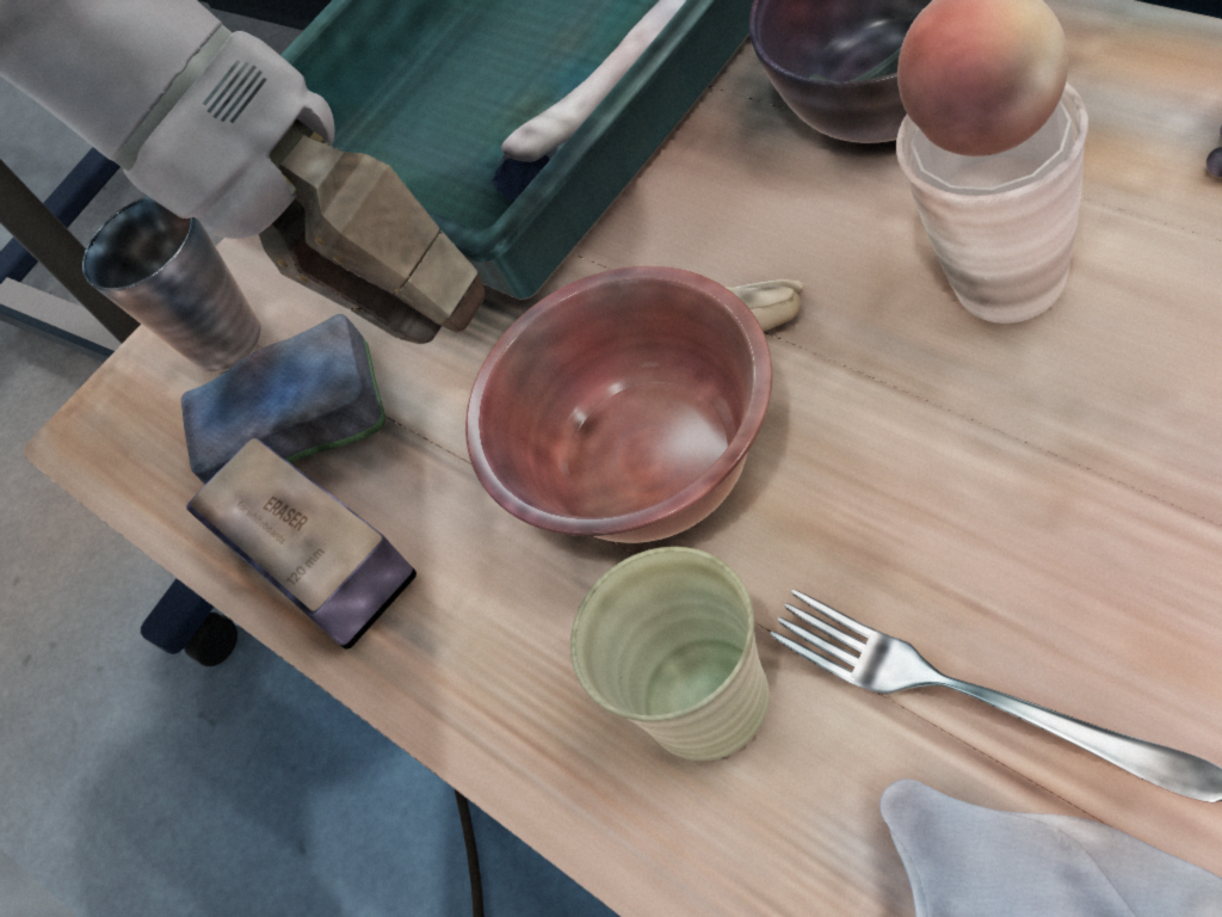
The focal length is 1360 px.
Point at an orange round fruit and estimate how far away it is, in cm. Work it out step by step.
Pixel: (980, 60)
Edges: (897, 78), (1066, 78)
Apparent span = 1066 - 897 = 169 px
True span ≈ 7.1 cm
Depth = focal length × true span / apparent span = 1360 × 7.1 / 169 = 57.1 cm
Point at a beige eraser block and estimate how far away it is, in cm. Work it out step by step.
Pixel: (300, 551)
Edges: (267, 579), (337, 499)
Apparent span = √((337 - 267)² + (579 - 499)²) = 106 px
True span ≈ 5.6 cm
Depth = focal length × true span / apparent span = 1360 × 5.6 / 106 = 71.8 cm
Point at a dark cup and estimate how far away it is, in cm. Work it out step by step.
Pixel: (162, 254)
Edges: (105, 221), (258, 340)
Apparent span = √((258 - 105)² + (340 - 221)²) = 194 px
True span ≈ 11.7 cm
Depth = focal length × true span / apparent span = 1360 × 11.7 / 194 = 82.0 cm
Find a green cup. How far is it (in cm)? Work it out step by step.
Pixel: (689, 674)
Edges: (591, 587), (768, 704)
Apparent span = √((768 - 591)² + (704 - 587)²) = 212 px
True span ≈ 9.9 cm
Depth = focal length × true span / apparent span = 1360 × 9.9 / 212 = 63.5 cm
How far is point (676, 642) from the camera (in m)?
0.651
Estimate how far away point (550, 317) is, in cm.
72.5
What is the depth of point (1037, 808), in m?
0.570
